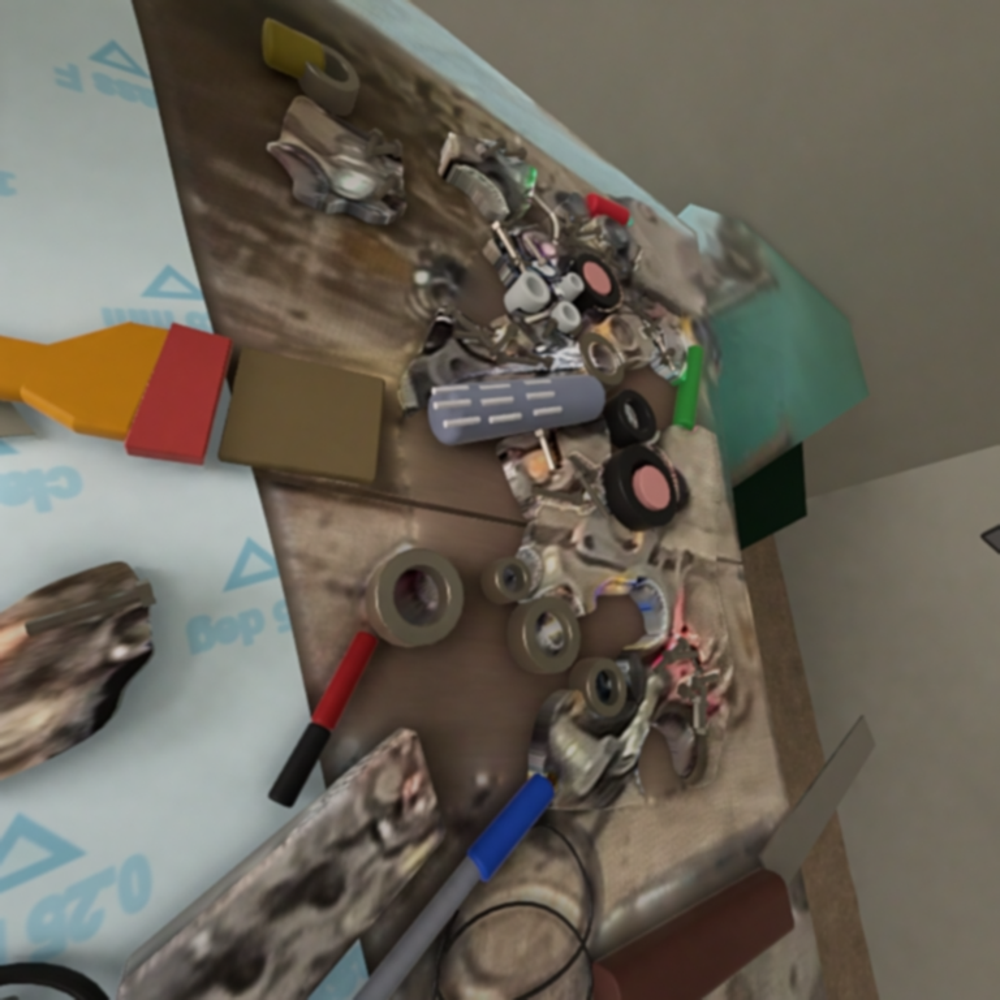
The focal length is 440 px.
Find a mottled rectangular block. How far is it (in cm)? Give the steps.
Location: (313, 889)
Endpoints: (253, 851), (342, 956)
Size in pixels = √((342 − 253)² + (956 − 851)²) = 138 px
Actual size ≈ 3.9 cm
Depth = focal length × actual size / size in pixels = 440 × 3.9 / 138 = 12.4 cm
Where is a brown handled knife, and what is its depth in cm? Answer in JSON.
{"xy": [685, 942], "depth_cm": 18.9}
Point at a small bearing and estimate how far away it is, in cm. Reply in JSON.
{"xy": [604, 679], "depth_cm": 21.8}
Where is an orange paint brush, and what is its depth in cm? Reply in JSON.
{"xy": [125, 382], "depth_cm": 14.1}
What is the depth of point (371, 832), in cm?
13.8
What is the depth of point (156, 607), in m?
0.138
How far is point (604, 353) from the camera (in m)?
0.296
